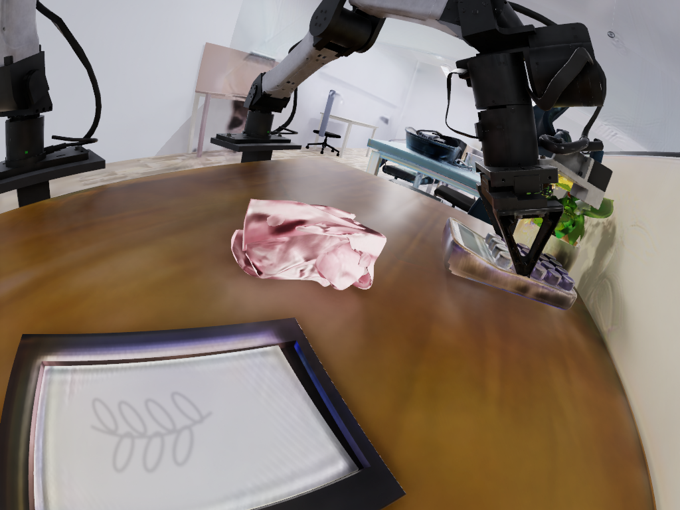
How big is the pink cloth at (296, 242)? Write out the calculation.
Real size ≈ 10.7 cm
Edge pixels: (234, 233), (379, 254)
Size in pixels = √((379 - 234)² + (254 - 233)²) = 147 px
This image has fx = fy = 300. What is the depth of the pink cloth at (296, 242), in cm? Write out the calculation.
Distance from the camera = focal length · real size / size in pixels = 300 · 10.7 / 147 = 21.8 cm
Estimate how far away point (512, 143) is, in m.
0.216
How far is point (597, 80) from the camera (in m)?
0.134
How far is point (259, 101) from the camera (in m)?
0.552
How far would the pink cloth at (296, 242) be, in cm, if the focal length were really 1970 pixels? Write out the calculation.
Distance from the camera = focal length · real size / size in pixels = 1970 · 10.7 / 147 = 143.4 cm
